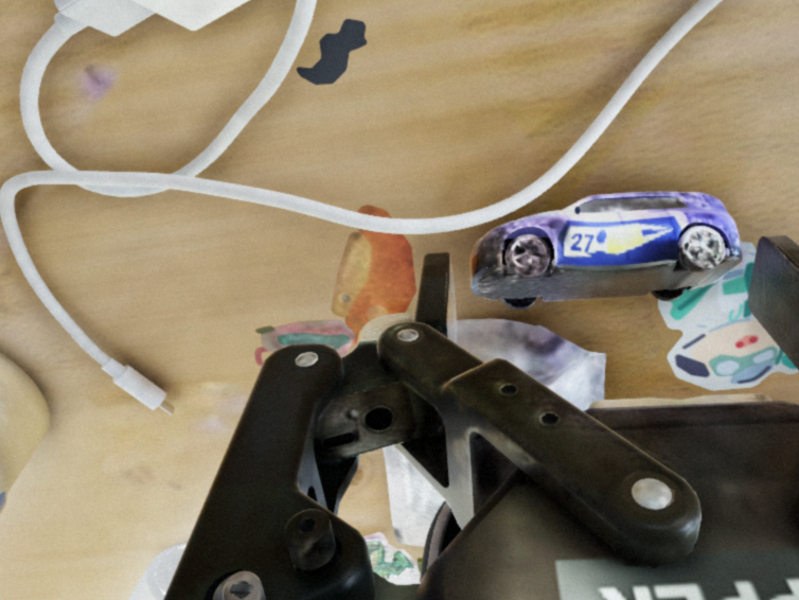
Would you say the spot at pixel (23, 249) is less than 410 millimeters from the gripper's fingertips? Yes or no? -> yes
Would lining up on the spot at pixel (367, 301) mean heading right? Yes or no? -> no
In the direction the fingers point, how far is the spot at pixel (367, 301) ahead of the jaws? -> 1.8 centimeters forward.
